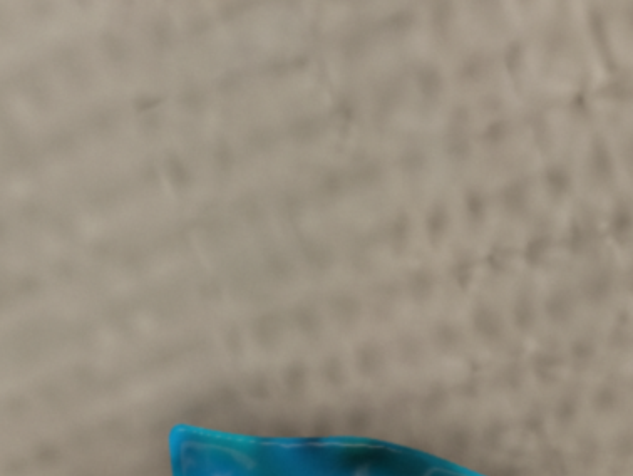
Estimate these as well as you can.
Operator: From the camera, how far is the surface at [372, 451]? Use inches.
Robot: 4.3 in from the camera.
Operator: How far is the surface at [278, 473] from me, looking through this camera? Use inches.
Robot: Roughly 4.3 in from the viewpoint.
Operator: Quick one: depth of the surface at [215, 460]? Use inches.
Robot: Roughly 4.4 in.
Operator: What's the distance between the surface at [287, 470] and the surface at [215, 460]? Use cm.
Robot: approx 1.4 cm
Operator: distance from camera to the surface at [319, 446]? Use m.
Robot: 0.110 m.
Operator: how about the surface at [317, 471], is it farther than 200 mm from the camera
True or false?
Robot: false
